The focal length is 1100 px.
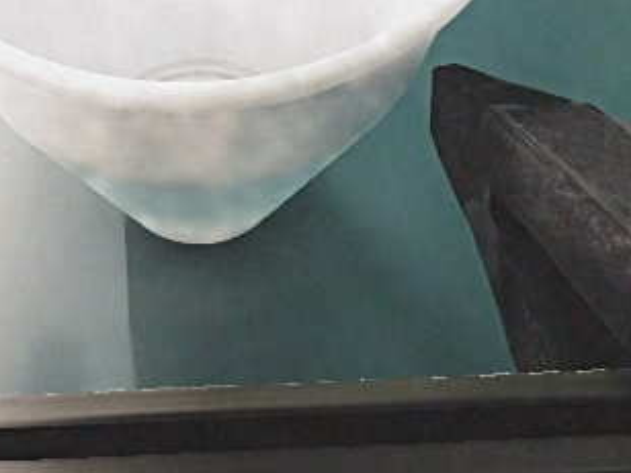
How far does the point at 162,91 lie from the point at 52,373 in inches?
3.26

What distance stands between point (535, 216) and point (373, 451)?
1.72 inches

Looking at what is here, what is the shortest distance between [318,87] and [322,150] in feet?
0.083

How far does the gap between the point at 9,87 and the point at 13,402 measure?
0.049m

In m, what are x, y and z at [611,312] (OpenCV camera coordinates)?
(0.025, 0.006, 0.098)

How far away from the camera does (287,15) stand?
18.7 centimetres

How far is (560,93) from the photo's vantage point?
212 mm

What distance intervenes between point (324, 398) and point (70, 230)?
0.112 metres

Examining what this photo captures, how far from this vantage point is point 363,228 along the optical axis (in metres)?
0.195

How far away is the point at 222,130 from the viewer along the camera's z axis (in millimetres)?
122

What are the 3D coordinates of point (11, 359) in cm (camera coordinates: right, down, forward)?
(-5.0, 2.0, 17.9)

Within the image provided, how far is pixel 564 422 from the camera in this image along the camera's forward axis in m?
0.090

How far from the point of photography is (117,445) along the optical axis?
0.087 metres

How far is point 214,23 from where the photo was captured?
0.193m

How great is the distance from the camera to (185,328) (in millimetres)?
184

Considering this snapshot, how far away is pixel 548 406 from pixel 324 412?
1.7 centimetres

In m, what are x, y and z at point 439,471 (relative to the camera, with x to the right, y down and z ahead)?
(0.009, 0.017, 0.083)

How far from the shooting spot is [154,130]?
0.398 feet
